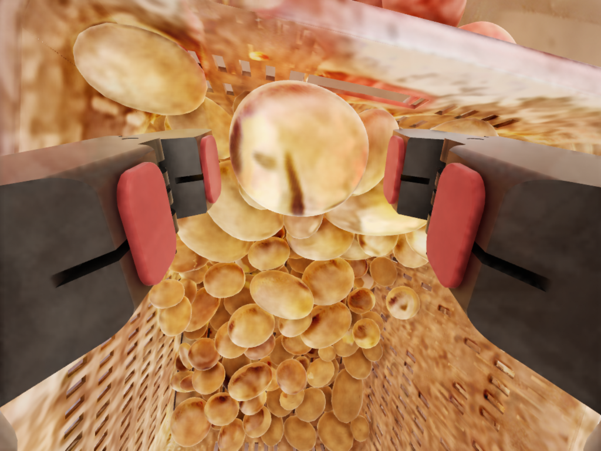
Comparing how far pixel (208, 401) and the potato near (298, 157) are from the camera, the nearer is the potato near (298, 157).
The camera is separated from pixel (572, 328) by fifty-two millimetres.
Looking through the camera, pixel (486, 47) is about one hundred thirty-four millimetres away.
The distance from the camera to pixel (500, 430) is two hundred twenty-seven millimetres.
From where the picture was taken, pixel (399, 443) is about three hundred fifty-two millimetres away.
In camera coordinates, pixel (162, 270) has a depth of eighty-four millimetres.
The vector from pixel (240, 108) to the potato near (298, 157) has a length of forty-two millimetres.
